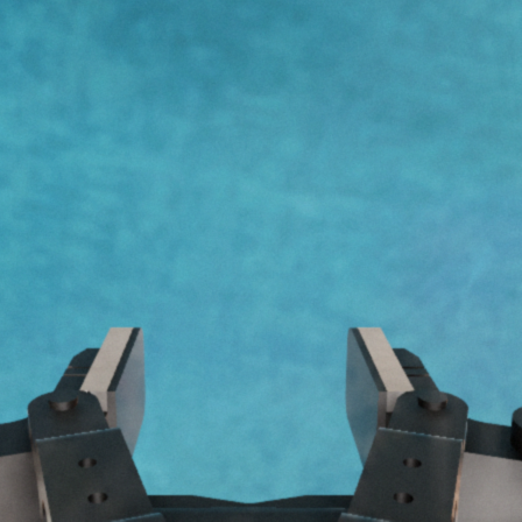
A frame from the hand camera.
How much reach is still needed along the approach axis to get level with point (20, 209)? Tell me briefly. About 0.216 m, forward only.
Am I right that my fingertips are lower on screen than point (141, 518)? No.
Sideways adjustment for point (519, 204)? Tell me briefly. About 0.138 m to the right.
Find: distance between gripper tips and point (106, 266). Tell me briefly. 0.236 m.
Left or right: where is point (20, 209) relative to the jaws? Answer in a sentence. That's left.
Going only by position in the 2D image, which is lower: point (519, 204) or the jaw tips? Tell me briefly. In the 2D image, the jaw tips appear lower than point (519, 204).
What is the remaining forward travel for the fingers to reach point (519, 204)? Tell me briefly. About 0.223 m along the axis.
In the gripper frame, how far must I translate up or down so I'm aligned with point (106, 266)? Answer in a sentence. The gripper should go 0.037 m down.
